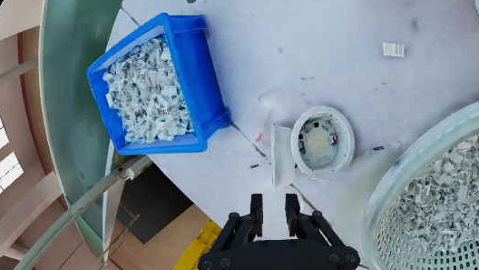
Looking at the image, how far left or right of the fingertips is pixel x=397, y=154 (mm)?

Estimate: 144 mm right.

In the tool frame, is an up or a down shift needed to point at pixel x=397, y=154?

Move the gripper up.

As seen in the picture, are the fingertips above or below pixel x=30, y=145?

In the picture, the fingertips are below pixel x=30, y=145.

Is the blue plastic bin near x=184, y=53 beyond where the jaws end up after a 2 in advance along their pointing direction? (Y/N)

Y

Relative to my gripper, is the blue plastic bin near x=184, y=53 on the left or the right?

Pretty sure it's left.

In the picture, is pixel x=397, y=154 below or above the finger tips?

Pixel x=397, y=154 appears above the finger tips in the picture.

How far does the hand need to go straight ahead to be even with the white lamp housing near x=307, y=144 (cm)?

6.2 cm forward.

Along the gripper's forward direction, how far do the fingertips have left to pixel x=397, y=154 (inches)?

Pixel x=397, y=154 is 2.0 in ahead.

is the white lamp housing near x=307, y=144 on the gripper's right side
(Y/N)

Y

